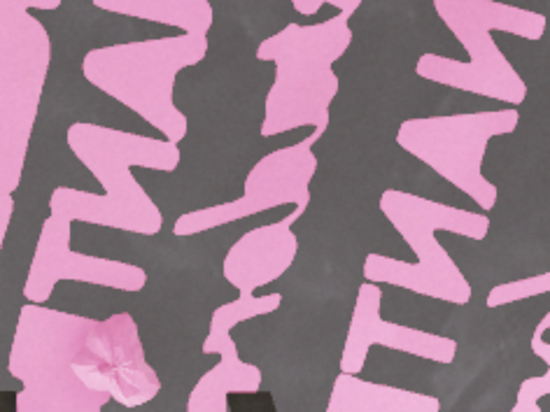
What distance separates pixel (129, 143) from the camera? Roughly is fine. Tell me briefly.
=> The distance between the lens and pixel (129, 143) is 24 centimetres.
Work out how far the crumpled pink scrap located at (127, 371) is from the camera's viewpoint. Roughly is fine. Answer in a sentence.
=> The crumpled pink scrap located at (127, 371) sits 23 centimetres from the camera.
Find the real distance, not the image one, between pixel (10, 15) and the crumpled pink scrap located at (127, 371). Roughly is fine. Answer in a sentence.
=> The actual distance between pixel (10, 15) and the crumpled pink scrap located at (127, 371) is close to 7 centimetres.
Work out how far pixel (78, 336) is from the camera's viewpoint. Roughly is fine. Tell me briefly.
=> The camera is separated from pixel (78, 336) by 24 centimetres.
